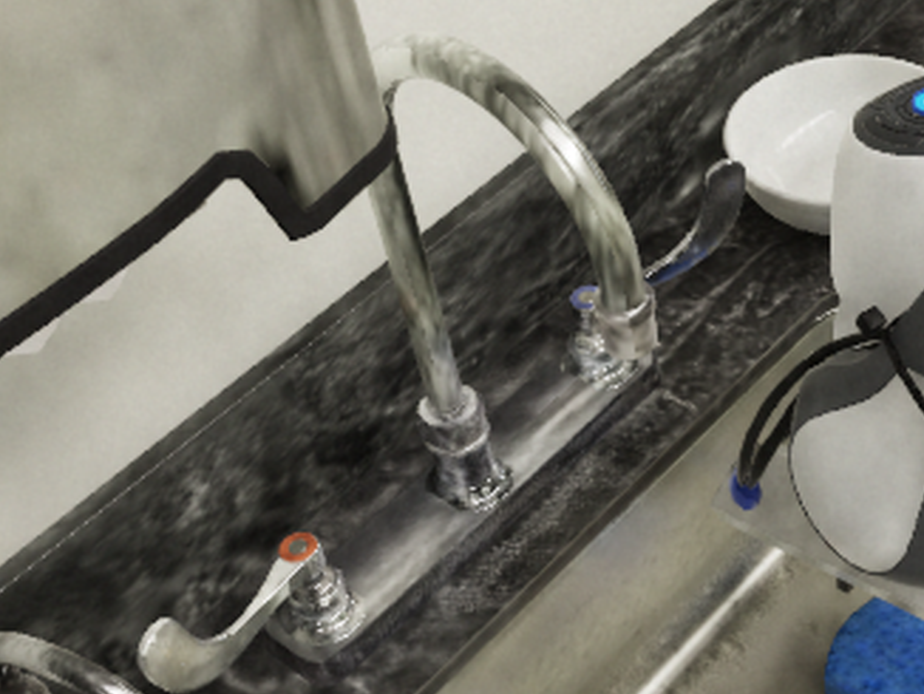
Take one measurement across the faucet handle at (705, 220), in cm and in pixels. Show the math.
Physical span ≈ 7.4 cm
Opposite edges: (666, 282), (742, 164)
Span in pixels = √((742 - 666)² + (282 - 164)²) = 140 px
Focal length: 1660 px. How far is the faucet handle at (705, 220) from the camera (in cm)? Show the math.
Distance = focal length × physical span / span in pixels = 1660 × 7.4 / 140 = 87.7 cm
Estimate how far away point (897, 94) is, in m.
0.683
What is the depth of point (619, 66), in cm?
92.4
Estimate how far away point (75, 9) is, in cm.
40.2
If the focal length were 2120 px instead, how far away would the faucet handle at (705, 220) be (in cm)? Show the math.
Distance = focal length × physical span / span in pixels = 2120 × 7.4 / 140 = 112.1 cm
